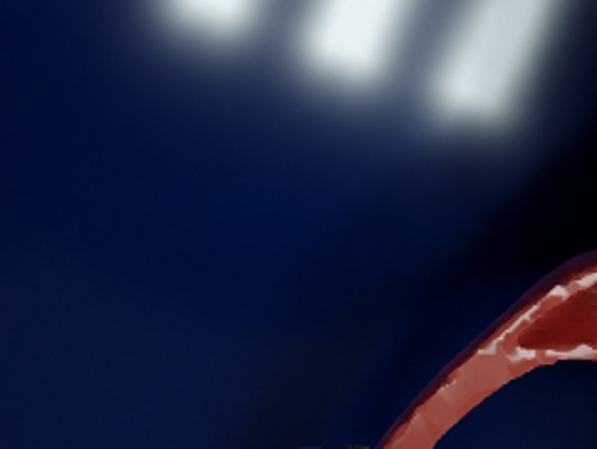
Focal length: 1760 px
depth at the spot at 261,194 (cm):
14.0
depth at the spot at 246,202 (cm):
14.0
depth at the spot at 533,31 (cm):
13.4
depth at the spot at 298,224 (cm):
14.1
